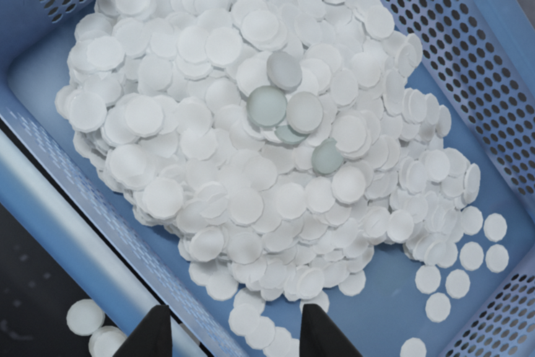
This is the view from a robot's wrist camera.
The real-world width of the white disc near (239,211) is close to 15 mm.
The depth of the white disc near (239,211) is 206 mm.
